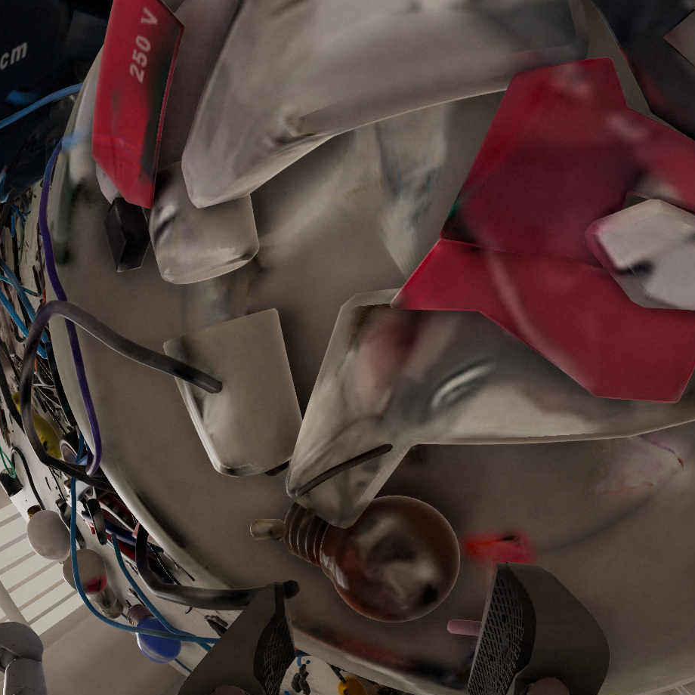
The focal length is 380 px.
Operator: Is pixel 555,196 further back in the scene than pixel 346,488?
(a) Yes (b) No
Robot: (b) No
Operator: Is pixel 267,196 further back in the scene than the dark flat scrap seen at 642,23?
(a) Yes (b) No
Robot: (a) Yes
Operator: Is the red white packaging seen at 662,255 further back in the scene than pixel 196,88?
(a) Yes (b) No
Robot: (b) No
